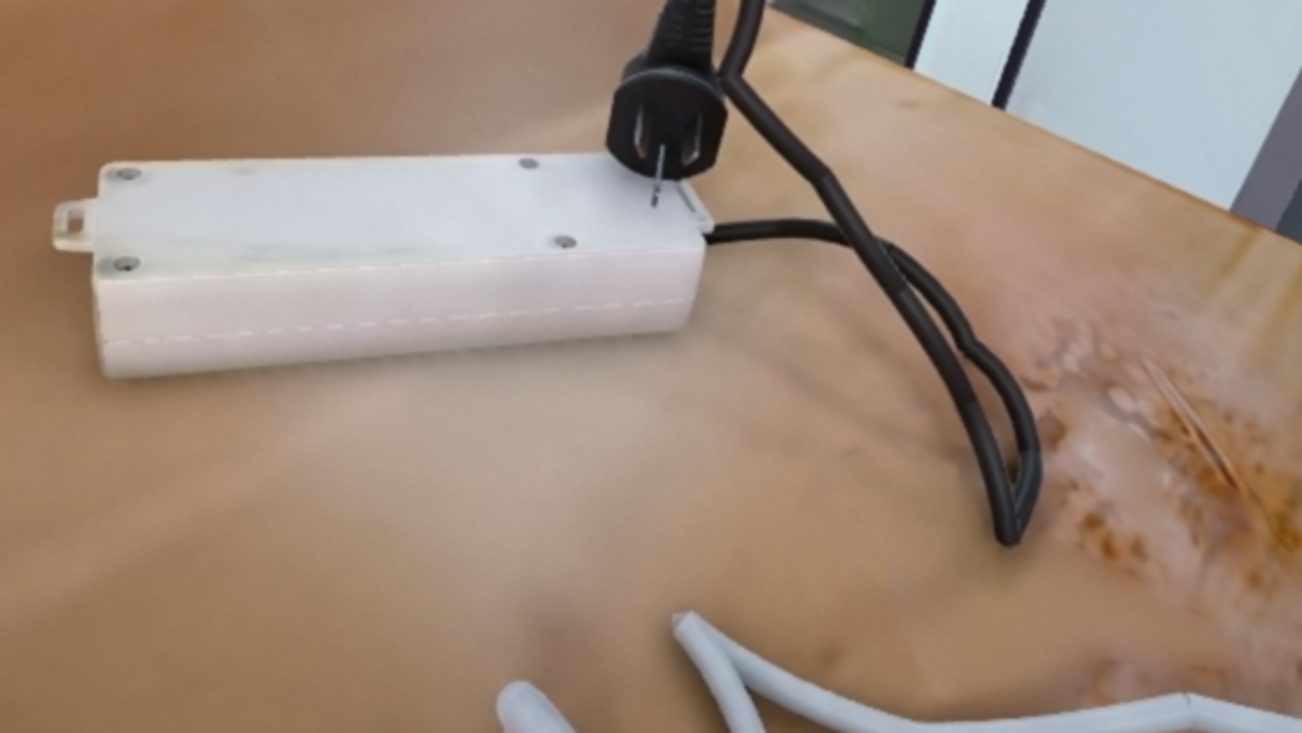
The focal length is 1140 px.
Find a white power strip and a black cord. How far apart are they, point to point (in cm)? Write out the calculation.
White power strip: pixel (598, 234), depth ≈ 31.5 cm
Black cord: pixel (647, 124), depth ≈ 31.9 cm
Gap in the image plane ≈ 3.3 cm
Depth gap = 31.9 - 31.5 = 0.4 cm
Total distance = √(gap in the image plane² + depth gap²) = √(3.3² + 0.4²) = 3.3 cm
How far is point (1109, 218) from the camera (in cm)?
45.7
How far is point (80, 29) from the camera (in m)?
0.42
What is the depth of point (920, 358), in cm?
34.9
